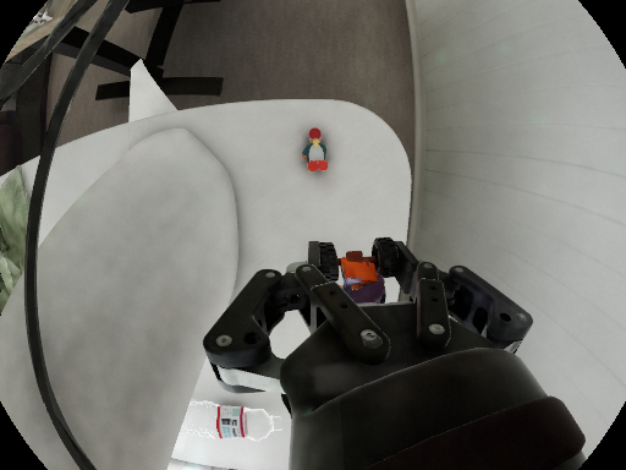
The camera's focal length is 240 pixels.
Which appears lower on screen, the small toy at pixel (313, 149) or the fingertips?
The fingertips.
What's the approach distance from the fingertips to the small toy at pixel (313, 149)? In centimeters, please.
4.5 cm.
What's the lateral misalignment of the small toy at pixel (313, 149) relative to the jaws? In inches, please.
Left by 1.1 in.
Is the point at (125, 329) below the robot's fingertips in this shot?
Yes.
